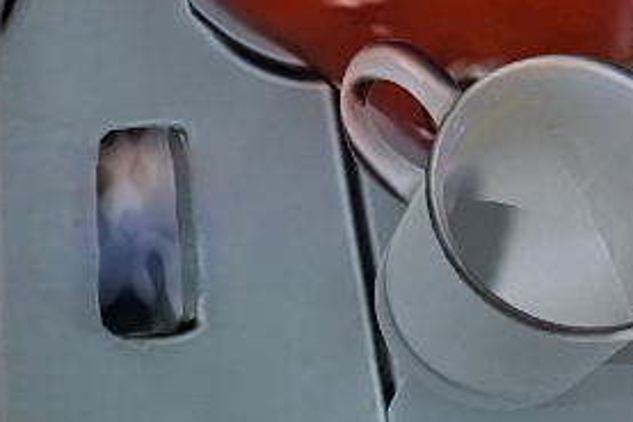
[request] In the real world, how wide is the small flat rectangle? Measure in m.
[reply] Edge to edge, the small flat rectangle spans 0.032 m.
